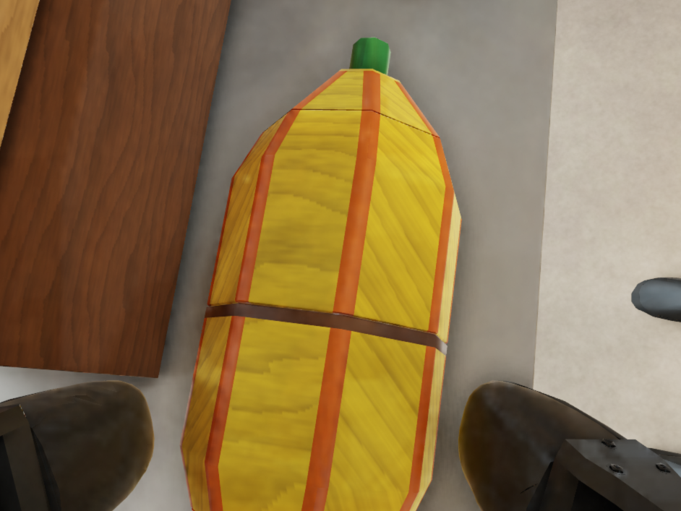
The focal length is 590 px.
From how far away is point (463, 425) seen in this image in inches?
4.21

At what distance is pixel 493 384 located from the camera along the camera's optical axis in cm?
10.7

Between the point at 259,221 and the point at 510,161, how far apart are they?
0.069m

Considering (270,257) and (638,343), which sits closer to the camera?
(270,257)

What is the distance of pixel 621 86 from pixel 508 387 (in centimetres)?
92.2

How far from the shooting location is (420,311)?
102mm

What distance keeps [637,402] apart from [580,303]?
0.489ft

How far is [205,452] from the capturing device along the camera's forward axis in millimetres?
98

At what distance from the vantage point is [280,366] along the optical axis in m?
0.096

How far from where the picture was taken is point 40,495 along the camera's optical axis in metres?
0.084

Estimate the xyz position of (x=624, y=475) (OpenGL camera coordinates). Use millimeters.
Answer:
(36, -28, -74)

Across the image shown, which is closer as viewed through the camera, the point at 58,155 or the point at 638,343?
the point at 58,155

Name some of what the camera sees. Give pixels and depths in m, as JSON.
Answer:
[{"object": "yellow pod", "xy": [301, 210], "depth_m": 0.102}]

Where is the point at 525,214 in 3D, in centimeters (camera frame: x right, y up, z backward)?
(4.3, 1.0, -13.7)

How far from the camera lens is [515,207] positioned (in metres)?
0.138

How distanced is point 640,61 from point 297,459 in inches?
38.51

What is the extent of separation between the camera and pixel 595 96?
0.896 meters

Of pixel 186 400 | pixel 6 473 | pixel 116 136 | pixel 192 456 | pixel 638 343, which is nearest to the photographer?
pixel 6 473
